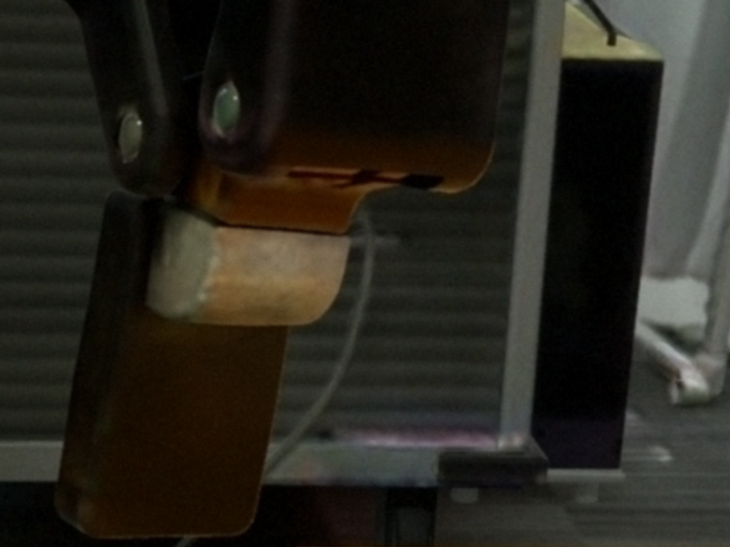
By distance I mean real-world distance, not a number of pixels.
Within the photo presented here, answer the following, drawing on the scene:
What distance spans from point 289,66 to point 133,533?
6.2 centimetres

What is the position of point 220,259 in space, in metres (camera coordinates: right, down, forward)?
(-0.015, -0.001, 0.254)

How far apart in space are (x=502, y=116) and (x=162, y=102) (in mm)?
2044

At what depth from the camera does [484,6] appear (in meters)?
0.25

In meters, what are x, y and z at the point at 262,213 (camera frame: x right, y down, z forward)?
(-0.010, -0.006, 0.255)

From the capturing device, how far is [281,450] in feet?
7.42

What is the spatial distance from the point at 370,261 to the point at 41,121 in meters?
0.32

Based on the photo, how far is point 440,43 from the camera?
0.803ft

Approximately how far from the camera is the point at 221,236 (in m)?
0.25

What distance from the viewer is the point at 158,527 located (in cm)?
27.3

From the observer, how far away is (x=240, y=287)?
0.26 meters

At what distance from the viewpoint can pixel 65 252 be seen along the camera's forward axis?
7.426ft

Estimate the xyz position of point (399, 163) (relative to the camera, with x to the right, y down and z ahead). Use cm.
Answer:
(0.3, -1.1, 24.6)

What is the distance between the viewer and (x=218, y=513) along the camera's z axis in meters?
0.28

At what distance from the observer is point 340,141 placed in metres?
0.24

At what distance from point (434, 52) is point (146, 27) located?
0.03m
